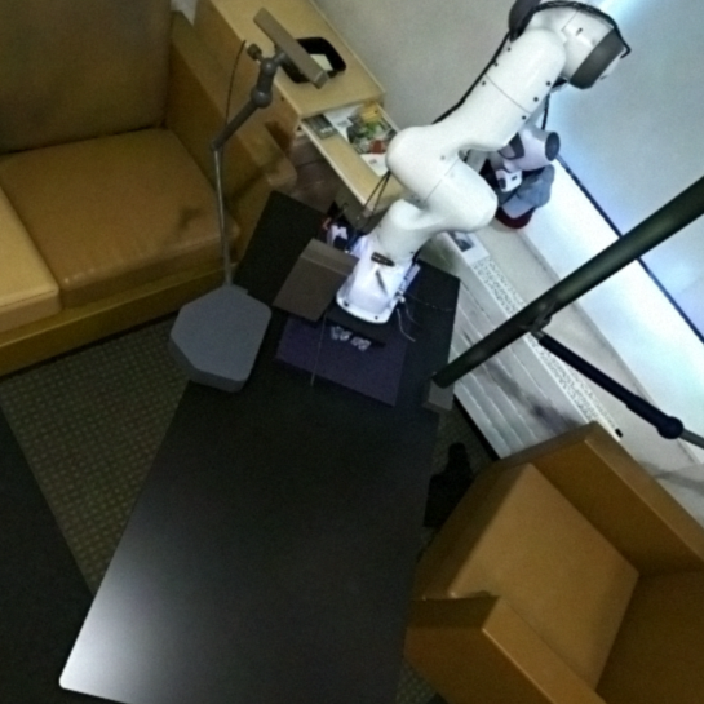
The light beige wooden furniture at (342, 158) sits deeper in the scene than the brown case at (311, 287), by fifty-six centimetres.
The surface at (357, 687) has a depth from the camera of one hundred one centimetres.
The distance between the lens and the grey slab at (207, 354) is one hundred eight centimetres.
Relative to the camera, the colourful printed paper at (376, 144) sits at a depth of one hundred seventy-nine centimetres.
